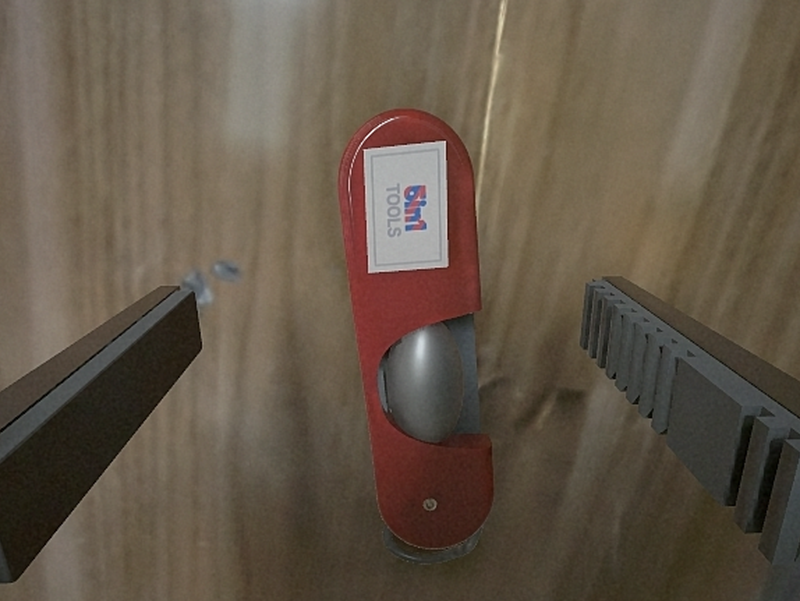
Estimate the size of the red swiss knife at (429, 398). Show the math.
Physical size ≈ 11.7 cm
Edge pixels: (397, 108), (447, 560)
Size in the image = √((447 - 397)² + (560 - 108)²) = 455 px
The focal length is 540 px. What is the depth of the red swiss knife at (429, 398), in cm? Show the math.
Distance = focal length × physical size / size in the image = 540 × 11.7 / 455 = 13.9 cm
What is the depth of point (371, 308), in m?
0.129
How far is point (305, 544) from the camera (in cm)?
19.0
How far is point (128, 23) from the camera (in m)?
0.138
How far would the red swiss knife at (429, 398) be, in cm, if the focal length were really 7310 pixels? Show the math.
Distance = focal length × physical size / size in the image = 7310 × 11.7 / 455 = 188.0 cm
